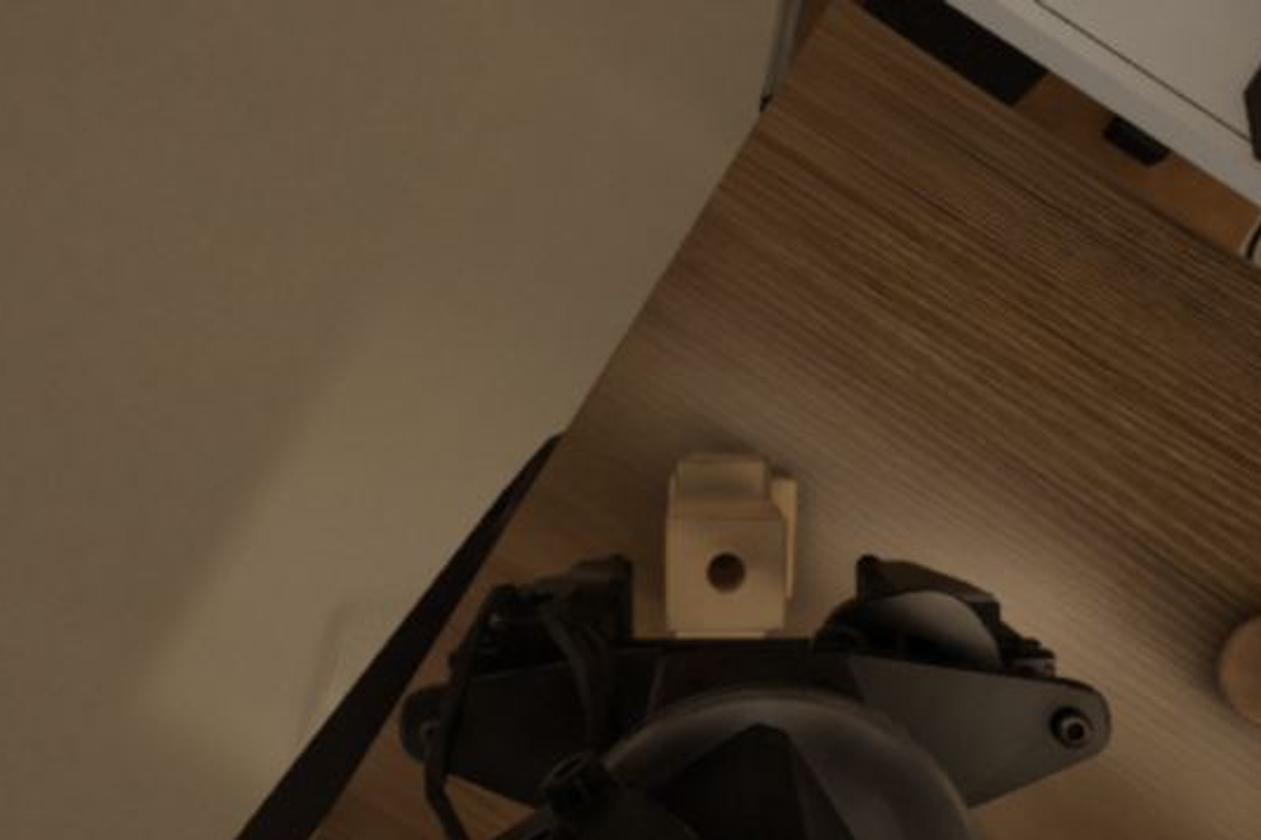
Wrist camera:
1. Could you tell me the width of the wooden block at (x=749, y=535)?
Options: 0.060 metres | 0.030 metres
0.030 metres
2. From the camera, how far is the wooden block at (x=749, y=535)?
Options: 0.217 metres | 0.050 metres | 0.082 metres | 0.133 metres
0.217 metres
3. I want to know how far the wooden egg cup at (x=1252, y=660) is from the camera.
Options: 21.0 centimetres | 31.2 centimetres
31.2 centimetres
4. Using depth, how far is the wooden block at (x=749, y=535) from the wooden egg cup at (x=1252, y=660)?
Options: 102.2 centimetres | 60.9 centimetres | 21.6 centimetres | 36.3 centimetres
21.6 centimetres
